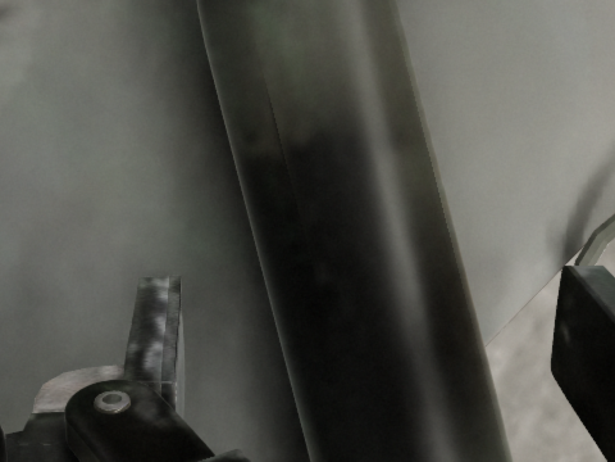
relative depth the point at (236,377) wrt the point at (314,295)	1.2 in
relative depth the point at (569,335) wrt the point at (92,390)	1.7 in
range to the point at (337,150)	6.8 in
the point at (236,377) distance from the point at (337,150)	2.4 in
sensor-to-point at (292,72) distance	6.8 in
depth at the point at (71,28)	7.8 in
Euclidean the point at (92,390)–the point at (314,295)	2.5 in
